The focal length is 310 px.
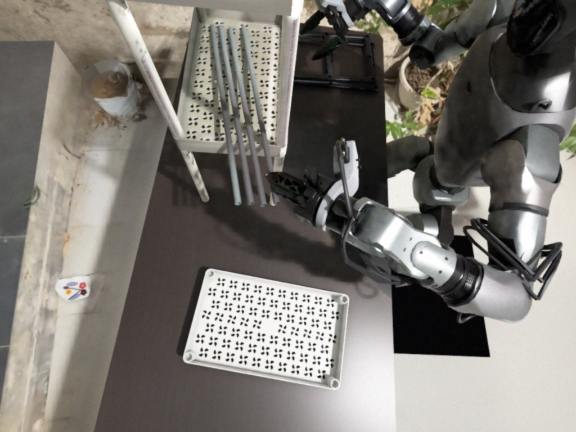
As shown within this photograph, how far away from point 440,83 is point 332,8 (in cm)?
122.9

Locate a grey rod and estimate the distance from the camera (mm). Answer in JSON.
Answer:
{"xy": [244, 33], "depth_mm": 588}

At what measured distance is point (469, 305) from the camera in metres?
0.37

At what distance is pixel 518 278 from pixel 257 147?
0.40 metres

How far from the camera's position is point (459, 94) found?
525 millimetres

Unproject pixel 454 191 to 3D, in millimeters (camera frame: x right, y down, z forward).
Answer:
(402, -59, 752)

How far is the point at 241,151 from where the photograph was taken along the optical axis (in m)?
0.47

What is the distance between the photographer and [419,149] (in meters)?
0.85

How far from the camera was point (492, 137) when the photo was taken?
0.46 metres

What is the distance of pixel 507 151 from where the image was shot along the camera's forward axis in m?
0.43

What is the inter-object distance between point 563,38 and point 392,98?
1.47 meters

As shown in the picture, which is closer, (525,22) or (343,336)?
(525,22)

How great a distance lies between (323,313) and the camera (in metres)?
0.67

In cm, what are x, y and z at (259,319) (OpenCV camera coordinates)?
(-6.0, 21.5, 64.9)

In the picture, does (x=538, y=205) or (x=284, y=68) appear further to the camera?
(x=538, y=205)

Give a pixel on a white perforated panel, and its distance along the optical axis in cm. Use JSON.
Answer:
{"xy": [193, 351], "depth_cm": 61.0}

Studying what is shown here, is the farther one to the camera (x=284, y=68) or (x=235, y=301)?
(x=235, y=301)

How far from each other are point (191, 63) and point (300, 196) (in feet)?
1.18

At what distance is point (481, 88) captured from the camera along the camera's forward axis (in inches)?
18.75
